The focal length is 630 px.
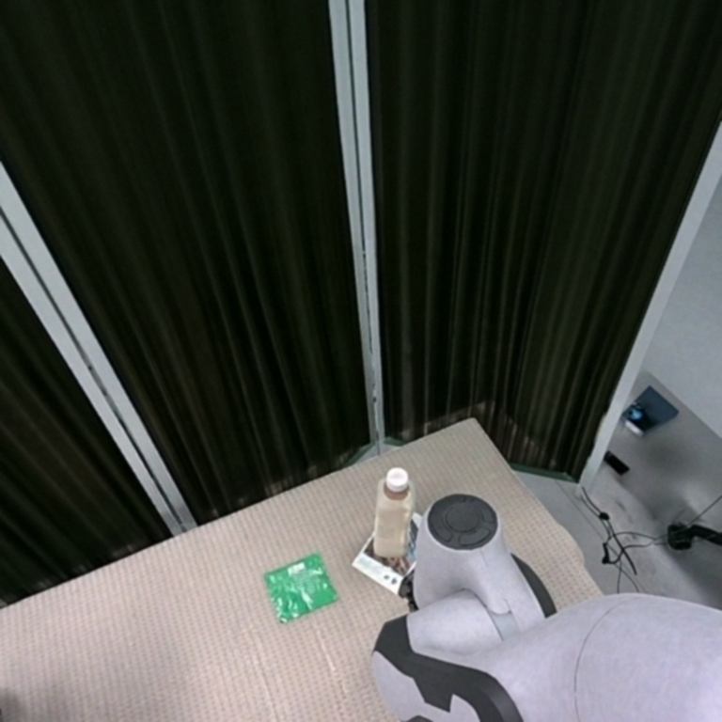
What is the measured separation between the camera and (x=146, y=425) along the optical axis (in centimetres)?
119.9

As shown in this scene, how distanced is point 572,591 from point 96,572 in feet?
2.575

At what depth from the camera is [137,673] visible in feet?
3.122

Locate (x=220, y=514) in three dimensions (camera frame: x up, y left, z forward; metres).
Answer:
(-0.378, 0.346, 1.548)

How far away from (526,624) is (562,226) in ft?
2.909

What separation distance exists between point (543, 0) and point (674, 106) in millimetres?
279

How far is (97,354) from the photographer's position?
102.4 cm

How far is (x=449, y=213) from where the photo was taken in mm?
1307

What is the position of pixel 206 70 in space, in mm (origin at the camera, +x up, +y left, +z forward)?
(430, 229, 933)

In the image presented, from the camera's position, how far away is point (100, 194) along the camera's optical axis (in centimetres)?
89.8

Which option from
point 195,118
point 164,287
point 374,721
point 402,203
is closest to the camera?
point 374,721

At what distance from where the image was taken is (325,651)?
957 mm

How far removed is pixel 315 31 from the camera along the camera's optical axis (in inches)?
41.43

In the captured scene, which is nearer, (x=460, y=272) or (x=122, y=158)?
(x=122, y=158)

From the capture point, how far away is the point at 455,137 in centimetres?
117.9

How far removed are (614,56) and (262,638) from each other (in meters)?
1.073

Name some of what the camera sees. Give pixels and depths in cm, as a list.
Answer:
- green packet [290, 595]: 101.2 cm
- beige bottle [392, 517]: 93.6 cm
